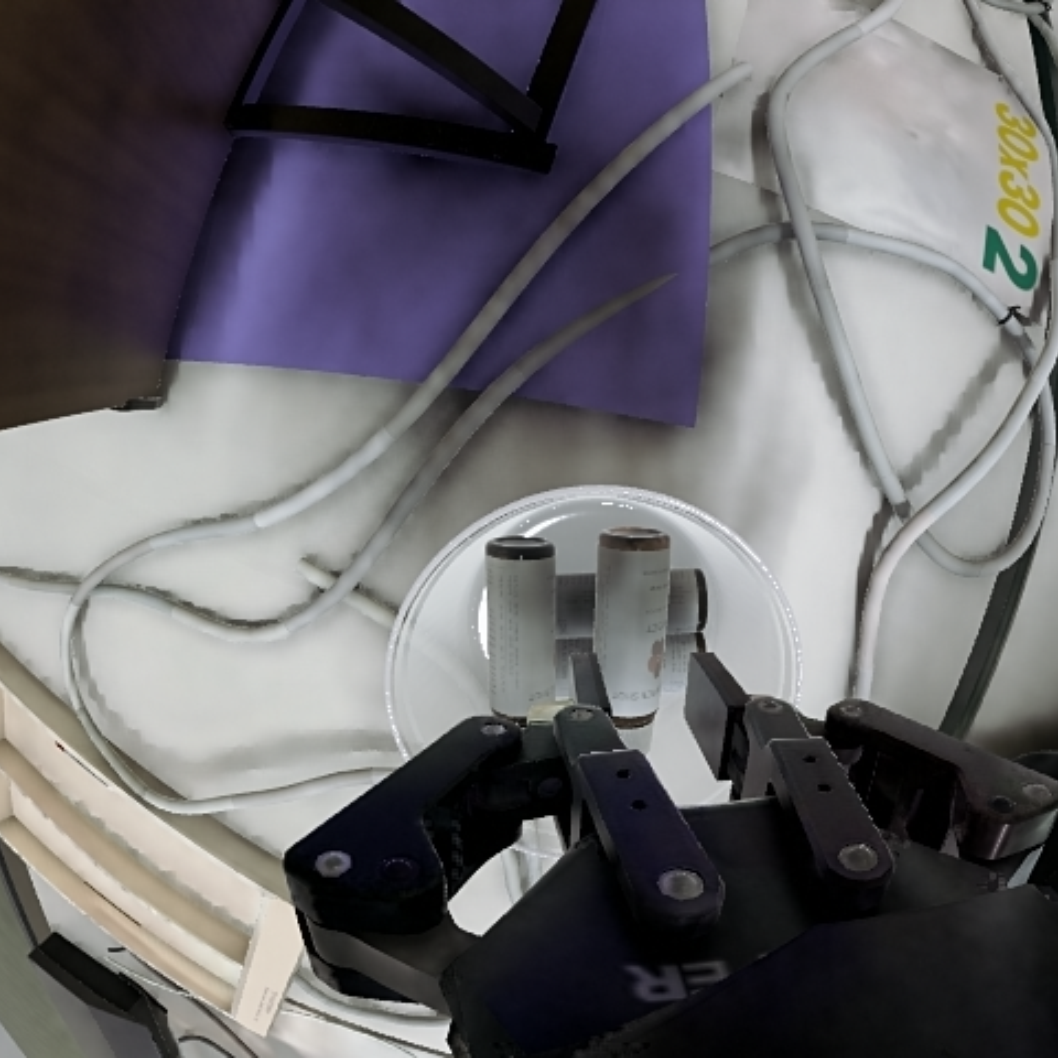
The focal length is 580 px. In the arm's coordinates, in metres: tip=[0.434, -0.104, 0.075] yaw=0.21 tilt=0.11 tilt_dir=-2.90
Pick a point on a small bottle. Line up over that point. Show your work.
Small bottle: pixel (519, 640)
Where the gripper would land: (637, 665)
Error right in the picture ≈ -0.038 m
Error up in the picture ≈ 0.007 m
Picture right, in the arm's axes = (cos(yaw), sin(yaw)) = (cos(0.21), sin(0.21)) = (0.978, 0.208)
Picture up, in the arm's axes = (-sin(yaw), cos(yaw)) = (-0.208, 0.978)
Move = error right × picture right + error up × picture up = -0.038 × (0.978, 0.208) + 0.007 × (-0.208, 0.978) = (-0.039, -0.001) m
New position = tip + move = (0.434, -0.104) + (-0.039, -0.001) = (0.395, -0.105) m
Length of the move = √((-0.039)² + (-0.001)²) = 0.039 m
Lined up already (within 0.02 m)? 0.039 ≥ 0.02, so no
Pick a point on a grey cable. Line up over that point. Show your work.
Grey cable: pixel (785, 87)
Where the gripper would land: (637, 665)
Error right in the picture ≈ 0.062 m
Error up in the picture ≈ 0.210 m
Picture right, in the arm's axes = (cos(yaw), sin(yaw)) = (cos(0.21), sin(0.21)) = (0.978, 0.208)
Picture up, in the arm's axes = (-sin(yaw), cos(yaw)) = (-0.208, 0.978)
Move = error right × picture right + error up × picture up = 0.062 × (0.978, 0.208) + 0.210 × (-0.208, 0.978) = (0.017, 0.218) m
New position = tip + move = (0.434, -0.104) + (0.017, 0.218) = (0.451, 0.114) m
Length of the move = √(0.017² + 0.218²) = 0.219 m
Lined up already (within 0.02 m)? 0.219 ≥ 0.02, so no
